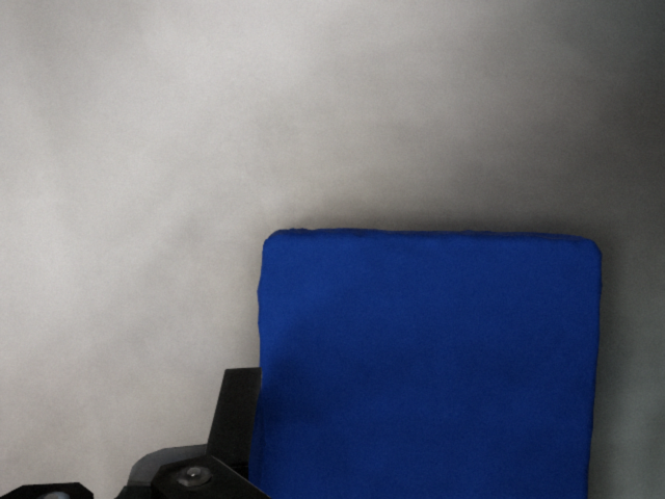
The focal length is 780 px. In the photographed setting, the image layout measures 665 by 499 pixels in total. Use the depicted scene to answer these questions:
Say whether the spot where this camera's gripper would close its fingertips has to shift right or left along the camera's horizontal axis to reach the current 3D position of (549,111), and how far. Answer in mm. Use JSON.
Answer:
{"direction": "right", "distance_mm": 22}

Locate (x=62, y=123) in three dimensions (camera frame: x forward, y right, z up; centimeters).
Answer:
(18.5, -6.4, 3.0)

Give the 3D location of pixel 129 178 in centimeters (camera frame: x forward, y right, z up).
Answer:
(18.6, -4.8, 1.7)

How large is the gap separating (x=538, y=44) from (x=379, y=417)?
94mm

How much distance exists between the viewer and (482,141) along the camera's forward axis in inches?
7.25

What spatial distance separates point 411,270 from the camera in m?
0.167

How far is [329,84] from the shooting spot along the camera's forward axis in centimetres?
18.4

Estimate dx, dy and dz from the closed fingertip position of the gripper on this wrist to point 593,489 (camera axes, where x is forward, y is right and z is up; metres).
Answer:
(0.019, 0.035, -0.029)

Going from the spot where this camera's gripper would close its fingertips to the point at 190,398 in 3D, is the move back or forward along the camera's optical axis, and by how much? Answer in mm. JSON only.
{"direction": "forward", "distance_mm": 19}

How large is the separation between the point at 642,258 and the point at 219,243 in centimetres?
10.1

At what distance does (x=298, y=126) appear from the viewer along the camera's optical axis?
0.605 ft

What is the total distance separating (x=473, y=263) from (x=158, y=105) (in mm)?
82

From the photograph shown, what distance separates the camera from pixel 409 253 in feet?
0.548

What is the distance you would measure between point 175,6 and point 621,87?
10.7cm

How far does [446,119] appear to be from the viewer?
184 millimetres

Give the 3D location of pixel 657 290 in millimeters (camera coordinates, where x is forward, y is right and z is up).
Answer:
(186, 77, -10)

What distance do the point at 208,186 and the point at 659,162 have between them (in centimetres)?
10.7

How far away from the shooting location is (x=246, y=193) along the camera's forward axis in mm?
186

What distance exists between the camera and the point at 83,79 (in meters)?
0.184

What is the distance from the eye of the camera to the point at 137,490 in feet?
0.383

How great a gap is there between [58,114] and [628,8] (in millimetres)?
136

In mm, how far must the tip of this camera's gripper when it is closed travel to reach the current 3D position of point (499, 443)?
15
